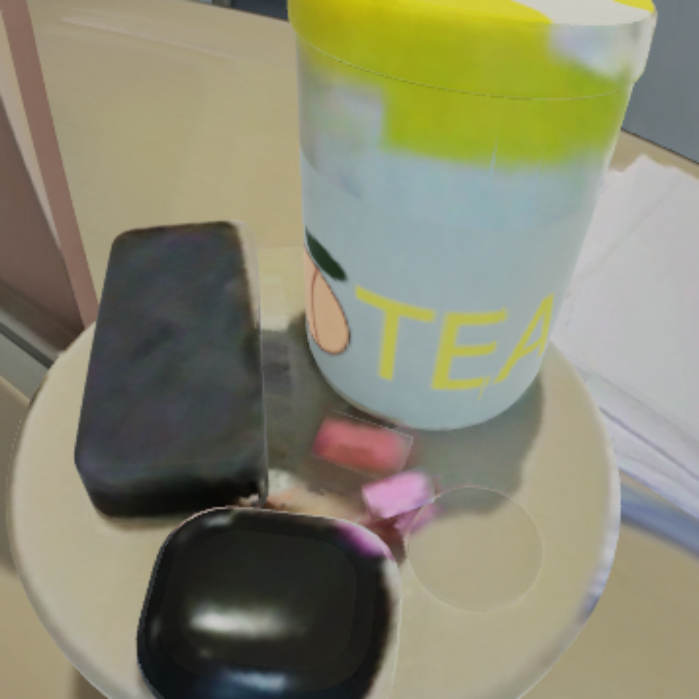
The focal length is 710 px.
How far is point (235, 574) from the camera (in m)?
0.153
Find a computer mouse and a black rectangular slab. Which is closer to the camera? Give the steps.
Computer mouse: at (292, 668), depth ≈ 14.0 cm
Black rectangular slab: at (171, 282), depth ≈ 21.7 cm
Comparison: 14.0 < 21.7
Closer to the camera: computer mouse
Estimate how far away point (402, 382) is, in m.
0.192
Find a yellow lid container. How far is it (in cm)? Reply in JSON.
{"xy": [386, 186], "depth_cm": 14.6}
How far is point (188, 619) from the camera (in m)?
0.146
